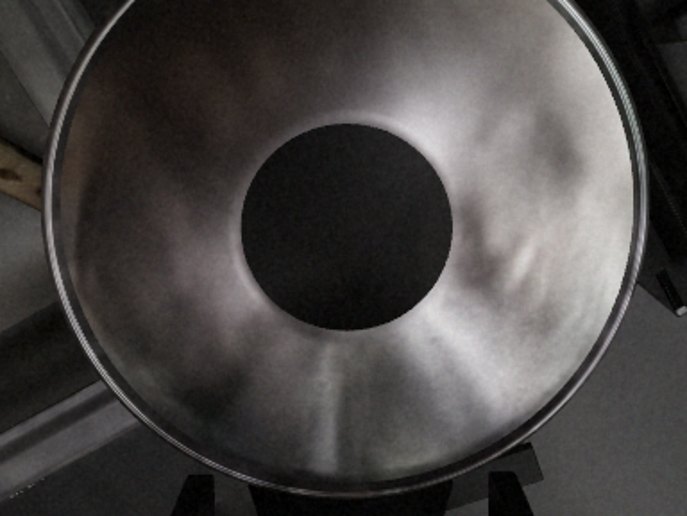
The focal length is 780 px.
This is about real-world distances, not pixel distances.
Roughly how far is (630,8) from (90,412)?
0.307m

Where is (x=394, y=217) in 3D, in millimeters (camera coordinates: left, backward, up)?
(-9, -141, 7)

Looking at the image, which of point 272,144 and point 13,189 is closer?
point 272,144

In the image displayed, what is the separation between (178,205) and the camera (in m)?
0.144

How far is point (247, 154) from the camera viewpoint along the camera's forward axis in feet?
0.458

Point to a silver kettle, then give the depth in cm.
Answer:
[374, 296], 14.5 cm

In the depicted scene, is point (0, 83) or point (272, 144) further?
point (0, 83)

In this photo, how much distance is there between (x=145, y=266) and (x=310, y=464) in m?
0.052

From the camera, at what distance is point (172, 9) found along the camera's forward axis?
0.138 metres

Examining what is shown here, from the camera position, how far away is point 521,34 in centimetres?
13.8

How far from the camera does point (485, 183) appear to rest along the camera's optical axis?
0.141 m

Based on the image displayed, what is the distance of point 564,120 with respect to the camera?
0.141m

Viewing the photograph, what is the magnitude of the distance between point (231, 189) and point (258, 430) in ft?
0.164

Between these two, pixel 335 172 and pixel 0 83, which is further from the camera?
pixel 0 83

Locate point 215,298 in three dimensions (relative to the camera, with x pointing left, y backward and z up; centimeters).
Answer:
(2.4, -14.8, -0.7)

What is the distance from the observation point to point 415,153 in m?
0.138

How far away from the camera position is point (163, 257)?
0.147 m

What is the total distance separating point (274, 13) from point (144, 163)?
37 mm
